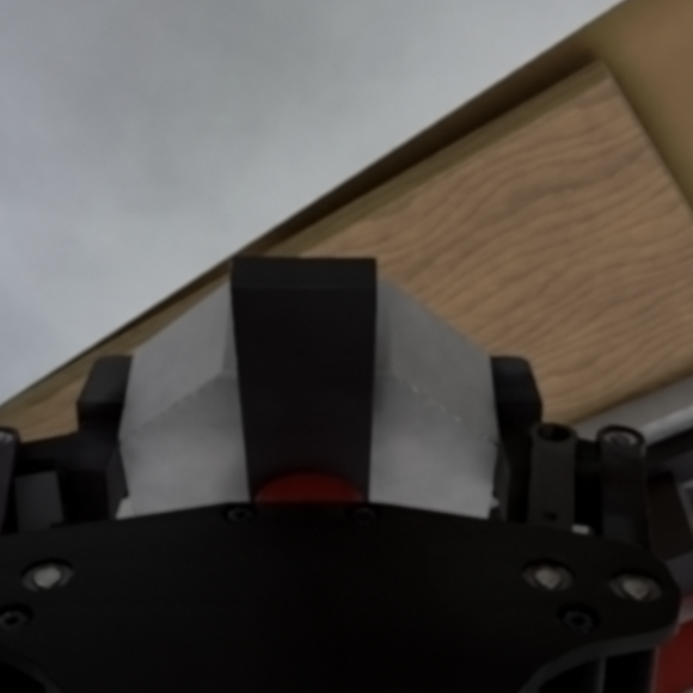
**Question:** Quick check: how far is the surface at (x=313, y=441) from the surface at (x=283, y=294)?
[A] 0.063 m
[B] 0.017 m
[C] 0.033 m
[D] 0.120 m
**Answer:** [C]

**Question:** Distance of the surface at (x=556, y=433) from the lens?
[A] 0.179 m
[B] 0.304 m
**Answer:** [A]

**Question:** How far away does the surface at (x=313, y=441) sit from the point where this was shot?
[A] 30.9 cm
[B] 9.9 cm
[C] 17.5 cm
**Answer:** [C]

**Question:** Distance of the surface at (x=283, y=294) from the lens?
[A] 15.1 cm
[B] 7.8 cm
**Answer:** [A]

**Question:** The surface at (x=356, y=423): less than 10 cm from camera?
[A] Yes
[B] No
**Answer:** [B]

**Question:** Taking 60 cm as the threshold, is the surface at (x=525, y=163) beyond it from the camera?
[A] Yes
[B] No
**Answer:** [B]

